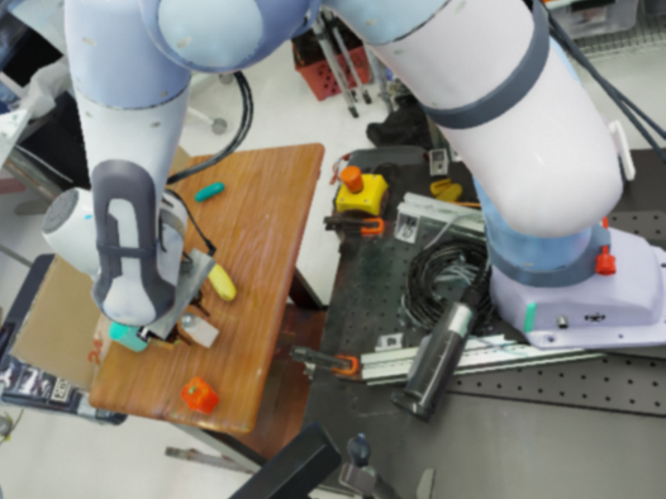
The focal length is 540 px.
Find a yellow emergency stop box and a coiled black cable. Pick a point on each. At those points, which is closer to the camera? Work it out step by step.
Yellow emergency stop box: at (358, 203), depth ≈ 98.8 cm
Coiled black cable: at (466, 252), depth ≈ 84.2 cm
Compare the depths: 84.2 < 98.8
Answer: coiled black cable
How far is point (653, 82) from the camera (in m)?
1.762
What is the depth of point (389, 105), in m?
2.127
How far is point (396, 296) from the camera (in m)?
0.898
